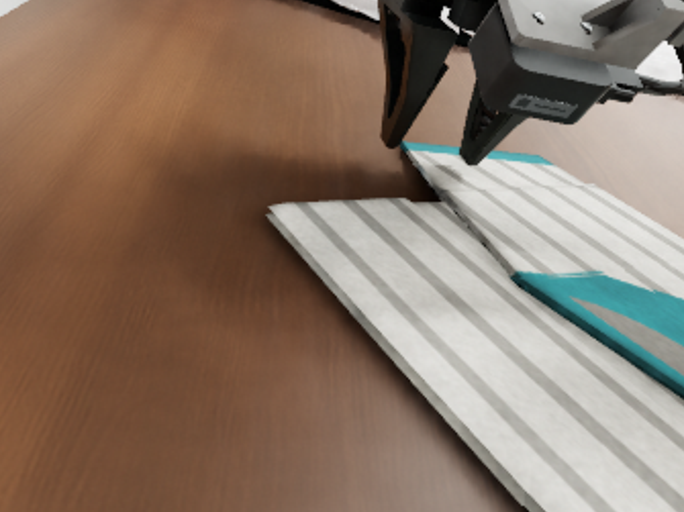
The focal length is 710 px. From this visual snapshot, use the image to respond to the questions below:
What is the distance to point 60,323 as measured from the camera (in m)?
0.22

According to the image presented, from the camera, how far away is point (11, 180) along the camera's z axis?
0.28 meters

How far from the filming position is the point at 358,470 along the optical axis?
213 mm

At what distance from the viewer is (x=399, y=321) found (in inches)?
10.38

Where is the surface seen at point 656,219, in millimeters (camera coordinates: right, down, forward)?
(171, -25, 451)

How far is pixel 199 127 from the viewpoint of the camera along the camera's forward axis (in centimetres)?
37.5

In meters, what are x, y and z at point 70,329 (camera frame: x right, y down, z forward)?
(-0.087, 0.024, 0.217)

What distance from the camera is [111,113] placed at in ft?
1.17

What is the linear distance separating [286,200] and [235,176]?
0.03 meters

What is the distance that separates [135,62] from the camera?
433 mm

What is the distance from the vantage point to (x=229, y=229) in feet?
0.97

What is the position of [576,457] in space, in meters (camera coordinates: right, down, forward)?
(0.064, 0.057, 0.234)

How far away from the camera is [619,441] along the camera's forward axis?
0.814 feet

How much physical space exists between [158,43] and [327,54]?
0.15 metres
